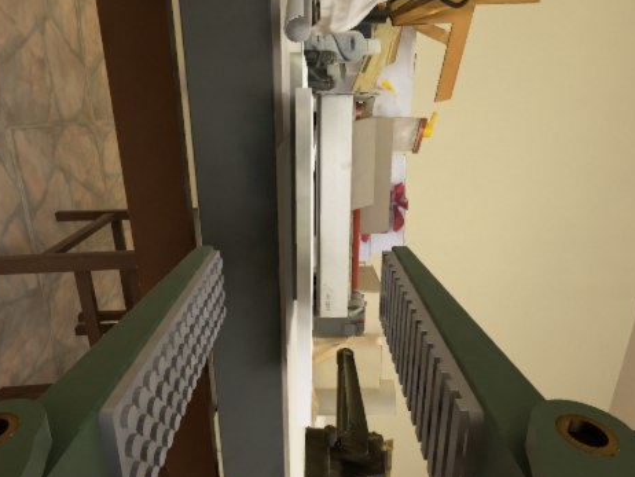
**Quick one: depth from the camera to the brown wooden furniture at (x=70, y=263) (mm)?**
941

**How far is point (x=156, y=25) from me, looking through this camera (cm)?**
58.7

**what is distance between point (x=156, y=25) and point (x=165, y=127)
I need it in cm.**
14.3

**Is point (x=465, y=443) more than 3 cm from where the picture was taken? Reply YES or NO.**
YES

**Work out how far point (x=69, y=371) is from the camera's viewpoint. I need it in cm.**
6.3

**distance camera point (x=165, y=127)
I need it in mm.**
636

